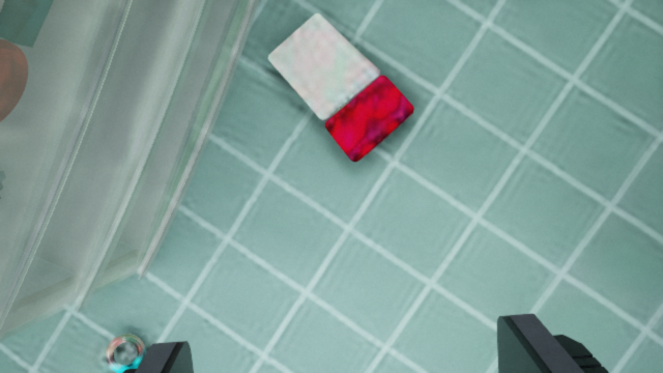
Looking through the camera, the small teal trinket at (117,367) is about 35.1 centimeters away.
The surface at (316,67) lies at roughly 32.8 centimeters from the camera.
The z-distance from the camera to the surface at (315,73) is 32.8 centimeters.
